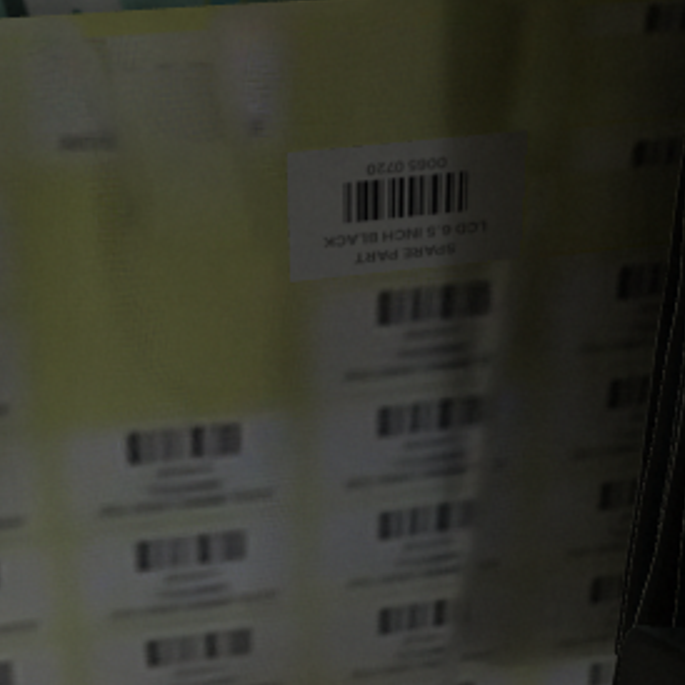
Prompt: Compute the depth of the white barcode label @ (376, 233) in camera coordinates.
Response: about 19.9 centimeters

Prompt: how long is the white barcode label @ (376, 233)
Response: about 3.9 centimeters

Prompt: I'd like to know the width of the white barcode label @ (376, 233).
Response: about 2.1 centimeters

